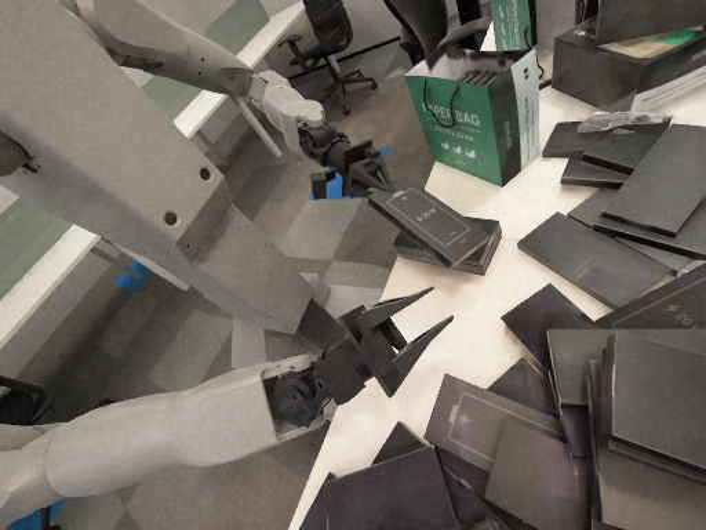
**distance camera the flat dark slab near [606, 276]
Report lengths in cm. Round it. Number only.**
49

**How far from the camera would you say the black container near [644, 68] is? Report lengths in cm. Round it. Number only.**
57

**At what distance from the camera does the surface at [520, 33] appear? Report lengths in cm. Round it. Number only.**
78

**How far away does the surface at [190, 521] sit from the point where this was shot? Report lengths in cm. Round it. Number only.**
137

